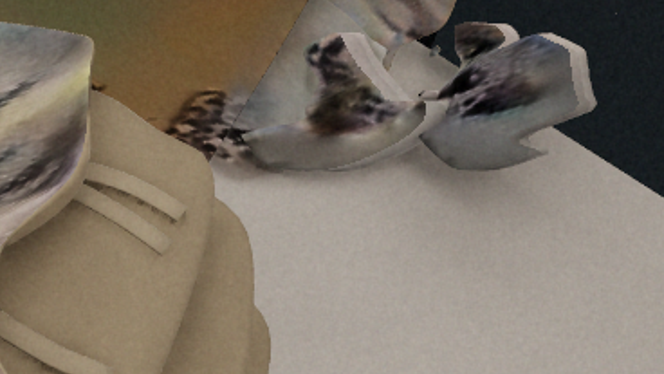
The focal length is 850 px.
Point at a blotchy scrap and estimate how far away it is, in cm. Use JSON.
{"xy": [518, 102], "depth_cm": 121.0}
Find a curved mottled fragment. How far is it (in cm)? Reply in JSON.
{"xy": [361, 134], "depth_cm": 120.6}
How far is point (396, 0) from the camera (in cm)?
134.6
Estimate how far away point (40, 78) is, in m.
0.606
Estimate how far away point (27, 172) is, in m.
0.556
